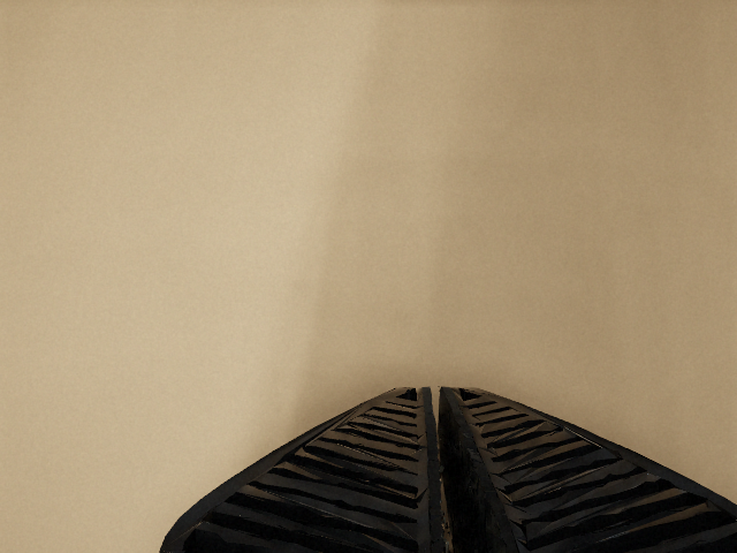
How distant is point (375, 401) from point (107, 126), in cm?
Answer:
Looks like 8.4 cm.
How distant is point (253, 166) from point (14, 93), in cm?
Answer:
Looks like 5.2 cm.
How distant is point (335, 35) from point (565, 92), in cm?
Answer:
Looks like 4.9 cm.
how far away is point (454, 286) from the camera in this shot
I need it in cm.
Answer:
About 13.9 cm from the camera.
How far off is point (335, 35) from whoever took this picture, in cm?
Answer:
Roughly 16.7 cm.
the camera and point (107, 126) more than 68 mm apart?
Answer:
yes
